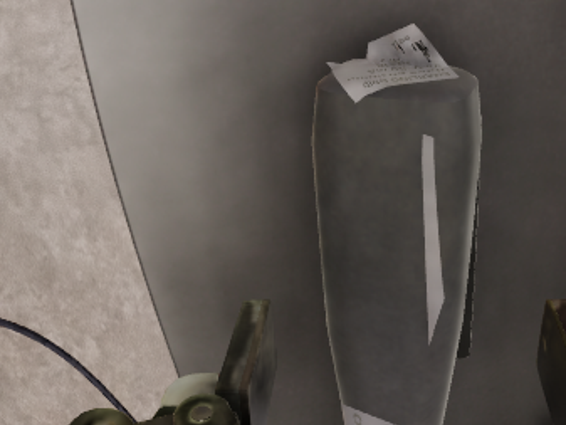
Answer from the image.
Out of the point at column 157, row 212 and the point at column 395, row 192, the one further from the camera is the point at column 157, row 212.
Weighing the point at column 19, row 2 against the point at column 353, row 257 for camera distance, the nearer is the point at column 353, row 257.
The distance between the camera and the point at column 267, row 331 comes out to 6 inches.
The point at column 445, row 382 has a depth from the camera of 8 inches.
